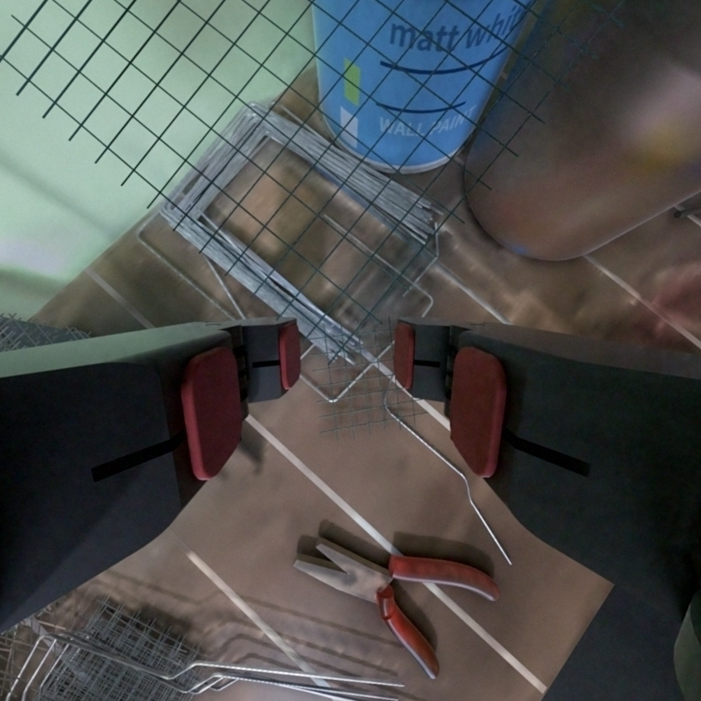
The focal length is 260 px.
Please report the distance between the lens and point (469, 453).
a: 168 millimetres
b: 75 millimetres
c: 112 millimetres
b
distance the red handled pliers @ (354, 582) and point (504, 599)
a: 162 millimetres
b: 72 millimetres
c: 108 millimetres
c
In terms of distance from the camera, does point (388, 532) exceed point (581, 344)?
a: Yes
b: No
a
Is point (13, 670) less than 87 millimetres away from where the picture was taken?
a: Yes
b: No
b
